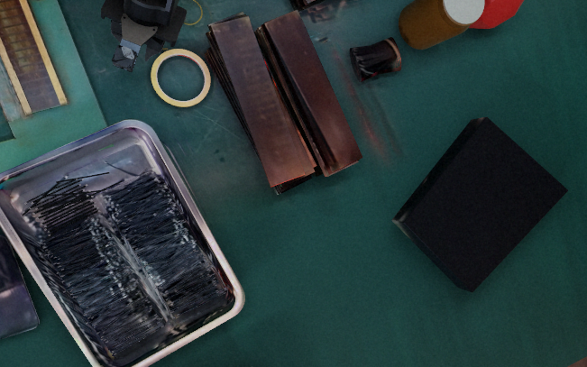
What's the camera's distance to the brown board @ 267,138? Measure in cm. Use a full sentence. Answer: The camera sees the brown board @ 267,138 at a depth of 101.5 cm.
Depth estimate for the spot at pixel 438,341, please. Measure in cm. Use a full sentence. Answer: From where the picture was taken, the spot at pixel 438,341 is about 118.8 cm away.
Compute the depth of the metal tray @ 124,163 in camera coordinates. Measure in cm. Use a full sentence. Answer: The scene depth at the metal tray @ 124,163 is 104.7 cm.
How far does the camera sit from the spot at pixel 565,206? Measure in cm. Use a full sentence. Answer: The distance between the lens and the spot at pixel 565,206 is 125.6 cm.
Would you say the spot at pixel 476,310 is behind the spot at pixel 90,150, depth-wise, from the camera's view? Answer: Yes
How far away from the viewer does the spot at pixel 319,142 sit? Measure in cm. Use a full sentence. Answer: The z-distance from the camera to the spot at pixel 319,142 is 104.5 cm.
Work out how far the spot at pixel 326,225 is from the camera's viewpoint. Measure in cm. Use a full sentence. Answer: Along the camera's viewing axis, the spot at pixel 326,225 is 112.9 cm out.
